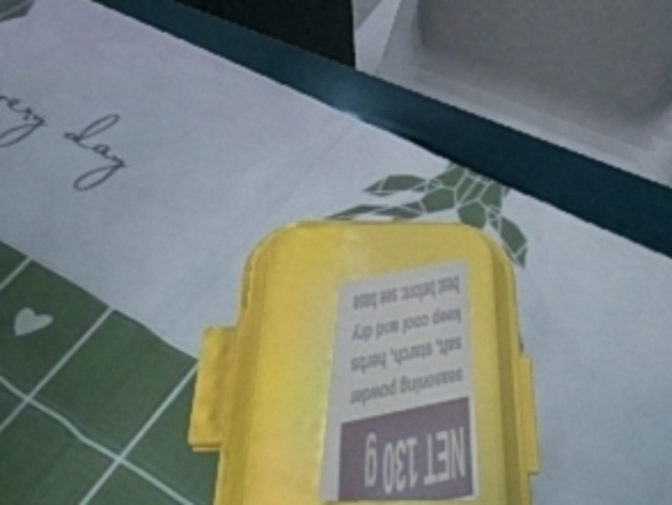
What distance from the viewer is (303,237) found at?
0.508 feet

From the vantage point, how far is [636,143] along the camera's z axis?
0.546 m

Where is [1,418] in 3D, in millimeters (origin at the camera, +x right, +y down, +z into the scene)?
(-128, 65, 292)

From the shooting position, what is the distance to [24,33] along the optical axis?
422 millimetres

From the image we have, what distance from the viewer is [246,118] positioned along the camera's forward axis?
0.376 m

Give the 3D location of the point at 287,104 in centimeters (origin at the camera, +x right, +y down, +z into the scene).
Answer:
(-2.3, -7.2, 38.0)

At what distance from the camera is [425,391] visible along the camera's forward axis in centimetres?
13.4

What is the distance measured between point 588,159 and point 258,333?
0.251 meters

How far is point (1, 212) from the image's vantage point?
1.154ft

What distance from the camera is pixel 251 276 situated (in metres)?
0.159

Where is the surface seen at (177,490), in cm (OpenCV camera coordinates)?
(-5.7, 8.7, 27.0)

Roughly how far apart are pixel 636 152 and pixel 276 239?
1.520 feet

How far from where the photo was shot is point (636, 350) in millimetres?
289

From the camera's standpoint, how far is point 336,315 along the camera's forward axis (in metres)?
0.144

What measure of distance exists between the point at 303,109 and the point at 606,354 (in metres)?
0.188

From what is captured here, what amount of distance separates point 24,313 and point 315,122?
0.516 ft
